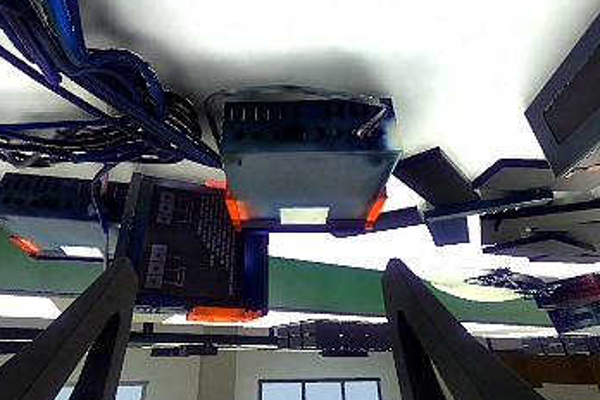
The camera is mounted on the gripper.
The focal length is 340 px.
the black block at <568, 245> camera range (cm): 28.9
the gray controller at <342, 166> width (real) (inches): 2.8
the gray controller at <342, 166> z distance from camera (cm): 14.3
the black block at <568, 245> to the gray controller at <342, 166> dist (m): 0.272
